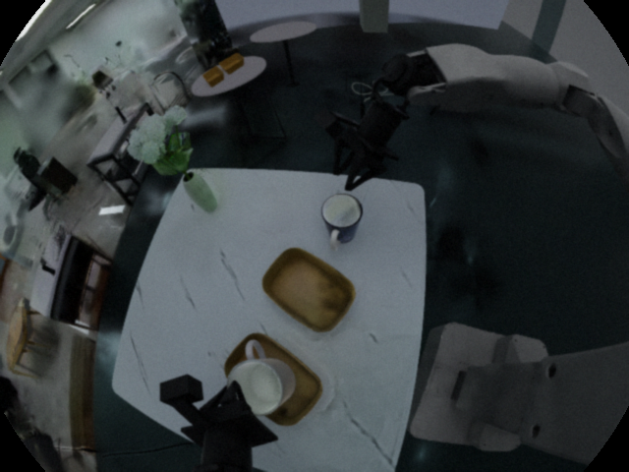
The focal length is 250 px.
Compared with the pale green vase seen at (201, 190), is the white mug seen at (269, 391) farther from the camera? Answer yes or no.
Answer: no
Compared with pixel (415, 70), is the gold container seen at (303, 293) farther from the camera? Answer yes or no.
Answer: yes
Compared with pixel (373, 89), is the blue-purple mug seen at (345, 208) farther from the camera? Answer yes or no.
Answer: yes
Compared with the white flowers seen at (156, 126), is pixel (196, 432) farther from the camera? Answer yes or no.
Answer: no
